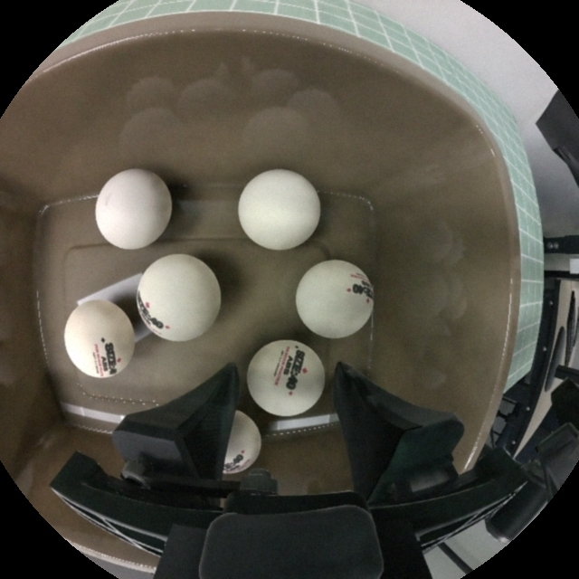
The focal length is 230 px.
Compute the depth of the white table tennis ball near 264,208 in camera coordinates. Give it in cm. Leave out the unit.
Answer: 9.1
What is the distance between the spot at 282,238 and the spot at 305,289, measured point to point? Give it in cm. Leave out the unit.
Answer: 2.6
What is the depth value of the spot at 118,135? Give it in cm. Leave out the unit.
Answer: 6.5
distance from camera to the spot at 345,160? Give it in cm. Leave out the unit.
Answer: 10.5
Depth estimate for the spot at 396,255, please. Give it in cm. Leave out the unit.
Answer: 13.0
